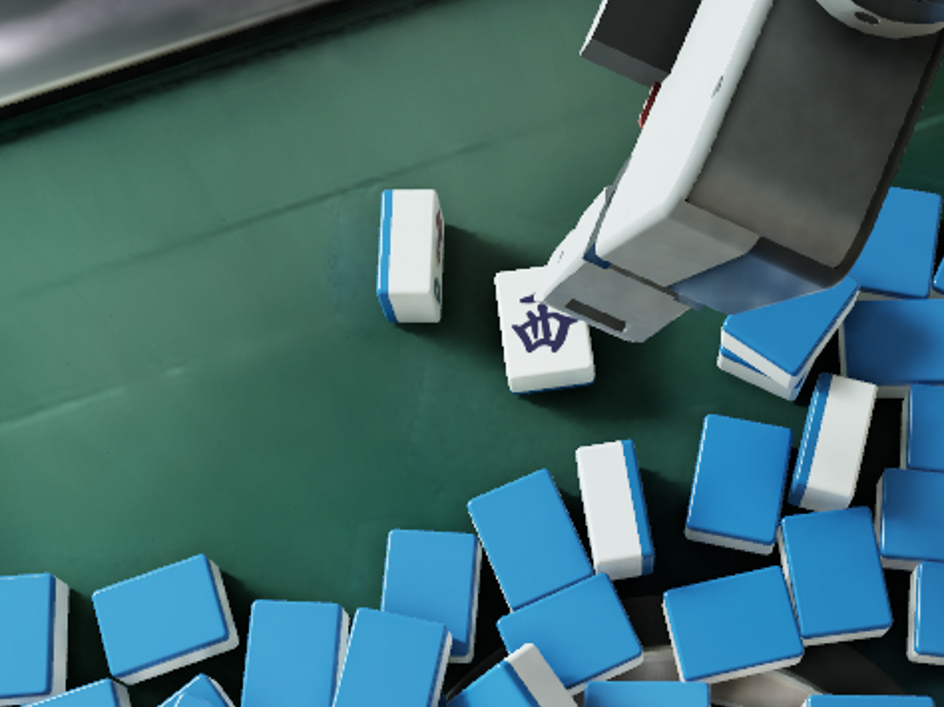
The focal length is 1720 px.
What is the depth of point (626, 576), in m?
0.66
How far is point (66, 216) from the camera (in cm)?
73.2
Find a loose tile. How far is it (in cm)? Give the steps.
Pixel: (727, 488)
Endpoints: (728, 547), (750, 422)
Apparent span = √((750 - 728)² + (547 - 422)²) = 127 px
Physical span ≈ 4.8 cm
Distance from the camera = focal length × physical span / apparent span = 1720 × 4.8 / 127 = 65.0 cm
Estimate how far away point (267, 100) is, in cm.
74.6
